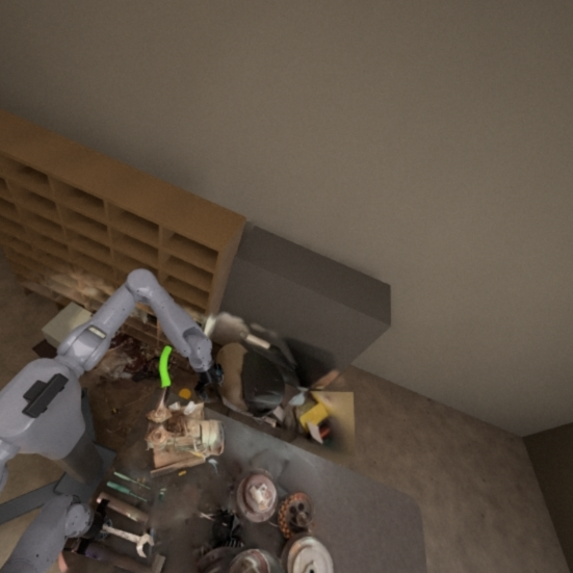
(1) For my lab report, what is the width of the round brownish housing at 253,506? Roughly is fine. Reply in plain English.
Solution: The estimated width of the round brownish housing at 253,506 is 0.16 metres.
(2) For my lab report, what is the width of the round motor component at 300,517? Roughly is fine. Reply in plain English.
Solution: The estimated width of the round motor component at 300,517 is 0.12 metres.
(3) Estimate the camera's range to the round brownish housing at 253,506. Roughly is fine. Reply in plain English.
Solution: Along the camera's viewing axis, the round brownish housing at 253,506 is 1.12 metres out.
